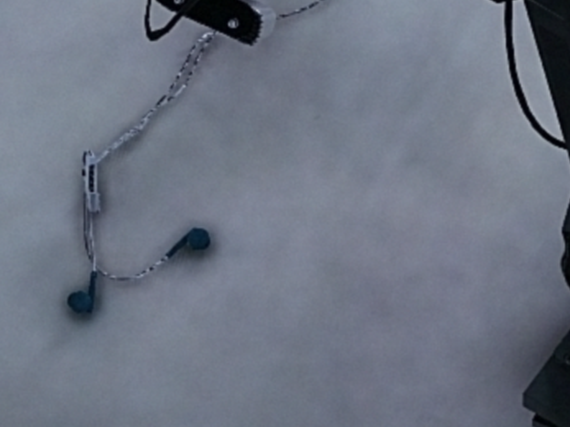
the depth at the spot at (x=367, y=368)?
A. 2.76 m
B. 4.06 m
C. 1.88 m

C. 1.88 m

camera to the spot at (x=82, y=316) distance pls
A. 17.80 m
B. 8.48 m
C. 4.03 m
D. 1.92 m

D. 1.92 m

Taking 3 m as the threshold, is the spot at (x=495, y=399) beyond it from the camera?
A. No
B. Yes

A. No

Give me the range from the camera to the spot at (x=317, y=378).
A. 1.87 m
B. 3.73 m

A. 1.87 m

